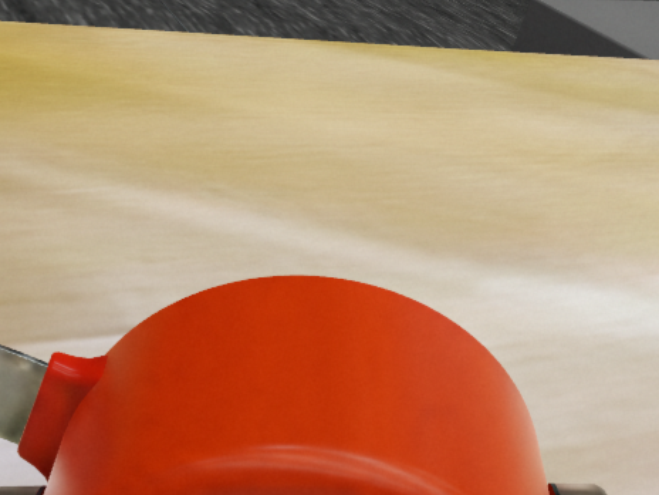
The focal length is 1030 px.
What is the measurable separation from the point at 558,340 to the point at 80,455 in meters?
0.183

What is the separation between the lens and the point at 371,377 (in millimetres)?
104

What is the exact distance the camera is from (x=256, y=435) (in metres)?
0.095

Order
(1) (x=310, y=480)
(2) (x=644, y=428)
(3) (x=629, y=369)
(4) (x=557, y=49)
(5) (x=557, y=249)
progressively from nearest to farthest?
1. (1) (x=310, y=480)
2. (2) (x=644, y=428)
3. (3) (x=629, y=369)
4. (5) (x=557, y=249)
5. (4) (x=557, y=49)

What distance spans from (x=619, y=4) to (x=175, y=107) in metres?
1.533

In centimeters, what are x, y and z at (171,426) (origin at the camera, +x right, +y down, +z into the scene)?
(-1.5, 1.7, 9.9)

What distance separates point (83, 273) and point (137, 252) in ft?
0.057

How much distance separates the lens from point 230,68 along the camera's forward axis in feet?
1.207

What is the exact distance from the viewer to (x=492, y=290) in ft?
0.921

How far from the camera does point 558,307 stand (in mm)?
282

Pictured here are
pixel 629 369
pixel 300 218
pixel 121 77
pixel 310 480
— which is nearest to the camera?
pixel 310 480

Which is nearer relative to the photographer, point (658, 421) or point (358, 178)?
point (658, 421)

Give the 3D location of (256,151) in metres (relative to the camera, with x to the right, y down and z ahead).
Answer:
(-0.022, -0.029, 0.316)

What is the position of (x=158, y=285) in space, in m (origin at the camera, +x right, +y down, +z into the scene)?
(-0.040, 0.009, 0.241)

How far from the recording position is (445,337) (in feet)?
0.387

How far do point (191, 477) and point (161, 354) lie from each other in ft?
0.073

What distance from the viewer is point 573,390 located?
24.9 centimetres

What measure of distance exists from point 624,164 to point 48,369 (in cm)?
30.9

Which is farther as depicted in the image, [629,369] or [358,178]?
[358,178]

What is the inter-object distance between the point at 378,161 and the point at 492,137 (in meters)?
0.064

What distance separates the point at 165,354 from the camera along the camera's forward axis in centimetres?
11.2

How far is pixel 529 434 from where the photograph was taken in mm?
120

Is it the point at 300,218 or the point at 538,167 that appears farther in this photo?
the point at 538,167
